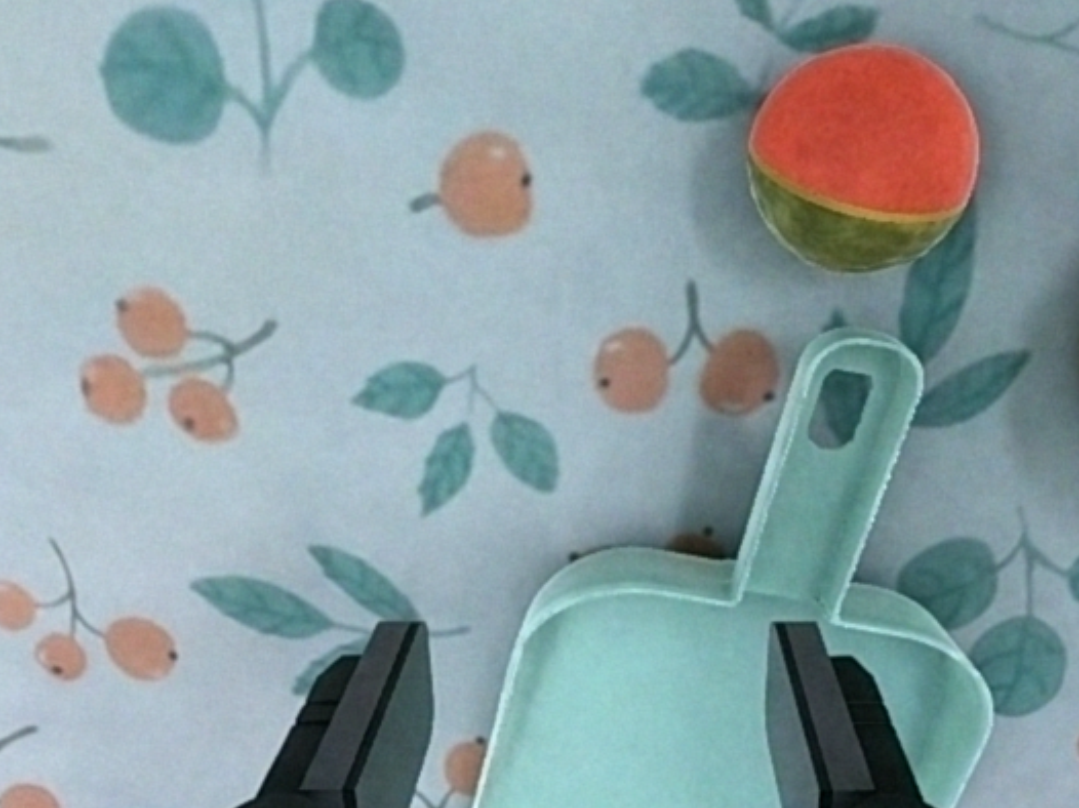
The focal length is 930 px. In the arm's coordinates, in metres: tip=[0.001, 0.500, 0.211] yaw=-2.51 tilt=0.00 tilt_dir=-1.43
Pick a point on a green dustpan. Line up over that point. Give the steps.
Green dustpan: at (649, 688)
Spot straight below the gripper: (612, 413)
Error right in the picture ~ 0.009 m
Error up in the picture ~ -0.087 m
Picture right, in the arm's axes = (cos(yaw), sin(yaw)) = (cos(-2.51), sin(-2.51)) = (-0.807, -0.590)
Picture up, in the arm's axes = (-sin(yaw), cos(yaw)) = (0.590, -0.807)
Move = error right * picture right + error up * picture up = 0.009 * (-0.807, -0.590) + (-0.087) * (0.590, -0.807) = (-0.059, 0.065) m
New position = tip + move = (0.001, 0.500) + (-0.059, 0.065) = (-0.058, 0.565) m
Distance to move = sqrt((-0.059)**2 + 0.065**2) = 0.088 m
Already lined up (within 0.02 m)? 0.088 >= 0.02, so no
